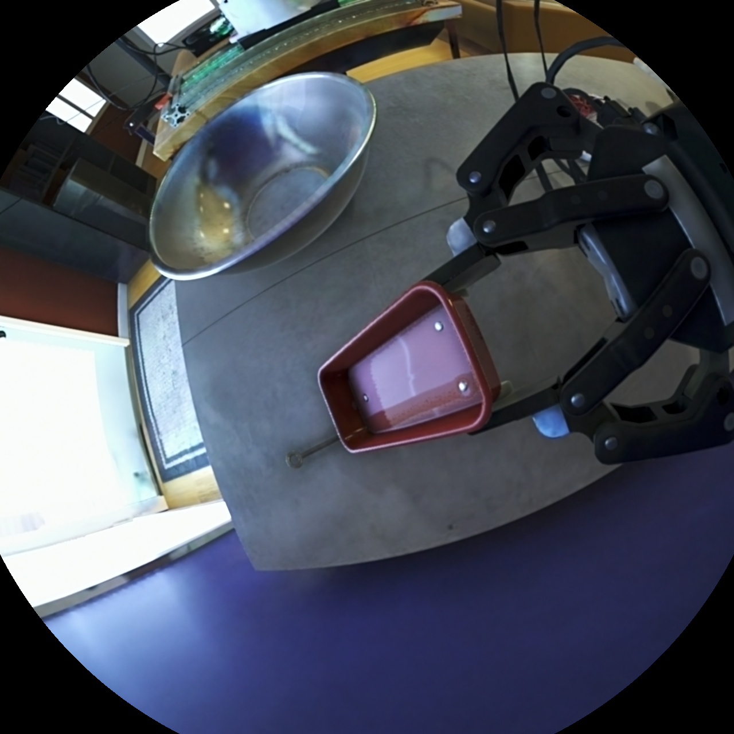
For my depth test, please say which of the red toy trailer @ (452, 390) and the steel mixing bowl @ (297, 147) is the farther object. Answer in a sentence.
Answer: Between the red toy trailer @ (452, 390) and the steel mixing bowl @ (297, 147), the one lying at greater depth is the steel mixing bowl.
How far away from the viewer does the point at (377, 188) sit? Answer in a sentence.
Answer: Looking through the camera, the point at (377, 188) is about 19.4cm away.
At what distance from the camera does the point at (655, 390) appear? Answer in a sentence.
Answer: Relative to the camera, the point at (655, 390) sits at a depth of 13.0cm.
Could you estimate how far the point at (114, 219) is from the camera? Answer in a sentence.
Answer: Looking through the camera, the point at (114, 219) is about 97.1cm away.
